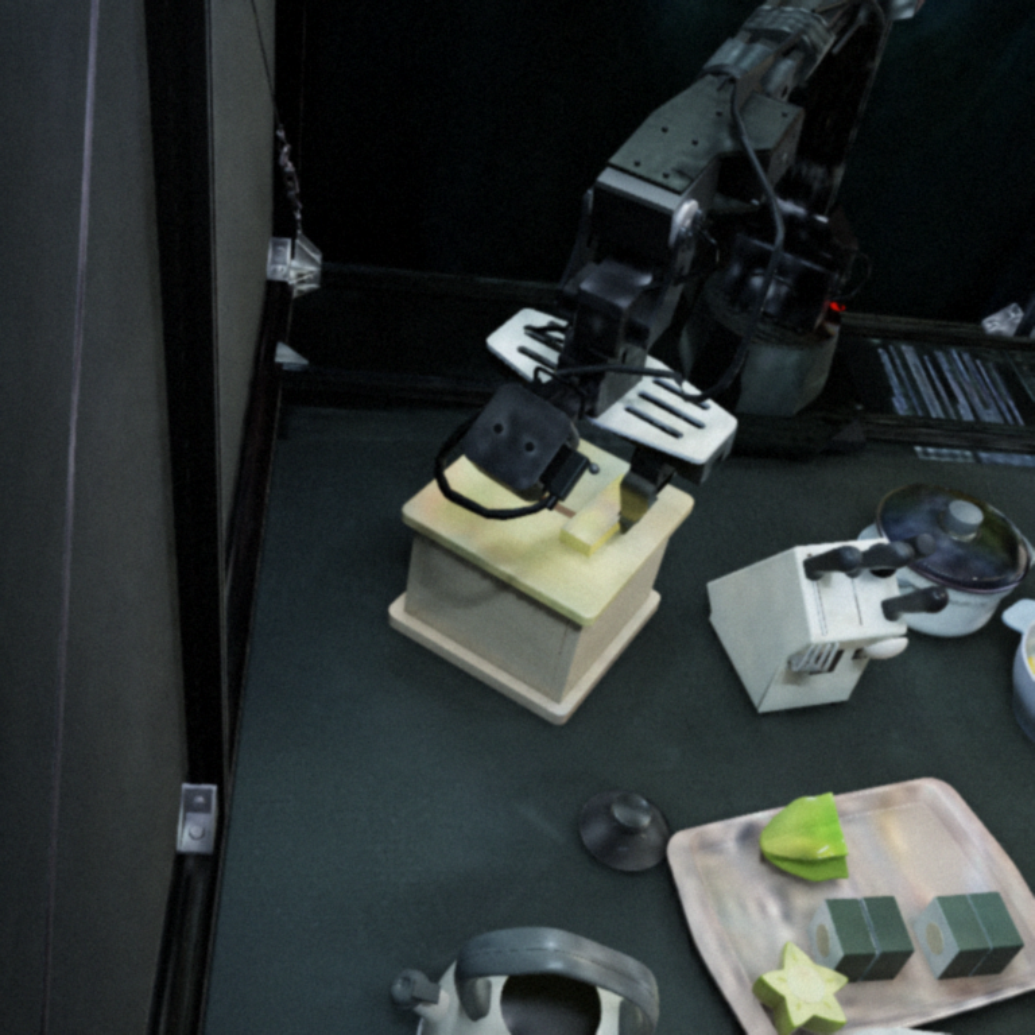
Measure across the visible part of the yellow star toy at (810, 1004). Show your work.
True span ≈ 5.0 cm
Edges: (762, 974), (843, 1025)
Span in the image = √((843 - 762)² + (1025 - 974)²) = 96 px
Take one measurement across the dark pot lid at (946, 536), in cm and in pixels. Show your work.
True span ≈ 11.8 cm
Edges: (880, 503), (1025, 575)
Span in the image = √((1025 - 880)² + (575 - 503)²) = 162 px
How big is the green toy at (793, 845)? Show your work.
True span ≈ 5.1 cm
Edges: (762, 854), (842, 833)
Span in the image = √((842 - 762)² + (854 - 833)²) = 83 px
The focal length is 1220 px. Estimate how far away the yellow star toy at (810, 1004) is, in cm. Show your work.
Depth = focal length × true span / span in the image = 1220 × 5.0 / 96 = 63.5 cm
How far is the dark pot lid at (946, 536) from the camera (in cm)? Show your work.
Depth = focal length × true span / span in the image = 1220 × 11.8 / 162 = 88.9 cm
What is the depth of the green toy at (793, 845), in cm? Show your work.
Depth = focal length × true span / span in the image = 1220 × 5.1 / 83 = 75.0 cm
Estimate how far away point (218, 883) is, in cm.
70.4
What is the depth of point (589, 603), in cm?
76.5
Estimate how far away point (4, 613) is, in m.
0.29
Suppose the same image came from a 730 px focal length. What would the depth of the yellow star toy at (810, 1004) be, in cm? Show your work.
Depth = focal length × true span / span in the image = 730 × 5.0 / 96 = 38.0 cm
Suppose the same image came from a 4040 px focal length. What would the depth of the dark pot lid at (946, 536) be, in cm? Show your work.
Depth = focal length × true span / span in the image = 4040 × 11.8 / 162 = 294.3 cm
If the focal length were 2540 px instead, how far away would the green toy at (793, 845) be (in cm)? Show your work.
Depth = focal length × true span / span in the image = 2540 × 5.1 / 83 = 156.1 cm
